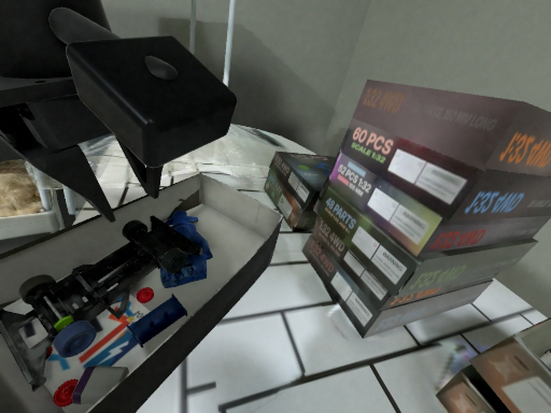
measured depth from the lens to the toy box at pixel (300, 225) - 375 millimeters.
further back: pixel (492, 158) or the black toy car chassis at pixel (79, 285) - The black toy car chassis at pixel (79, 285).
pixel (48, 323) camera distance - 164 millimeters.
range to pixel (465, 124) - 160 millimeters.
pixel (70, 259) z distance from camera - 214 millimeters.
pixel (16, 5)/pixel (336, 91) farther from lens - Pixel (336, 91).
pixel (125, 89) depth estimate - 72 millimeters.
